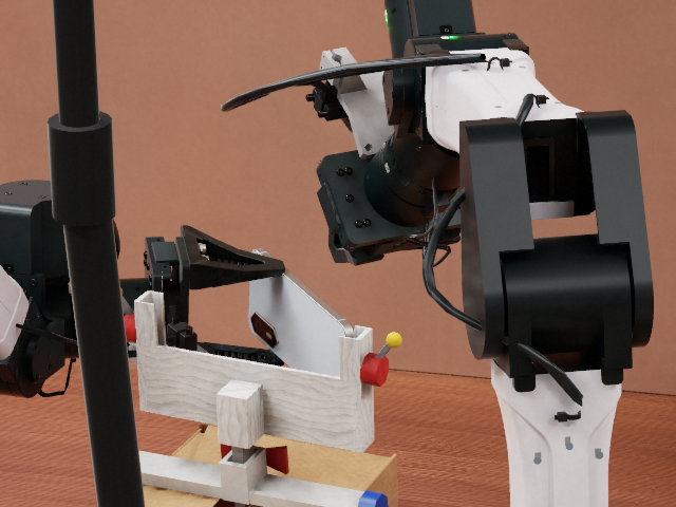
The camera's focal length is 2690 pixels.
* **camera depth of pixel x=239, y=206 (m):** 2.3
* **3D distance between pixel x=669, y=111 and pixel x=264, y=13 (m):** 0.3
* **pixel x=15, y=483 vs pixel x=416, y=203 nearer:** pixel x=416, y=203
* **camera-nearest of pixel x=264, y=13 and pixel x=637, y=262:** pixel x=637, y=262
* **pixel x=380, y=183 z-depth (m):** 1.8
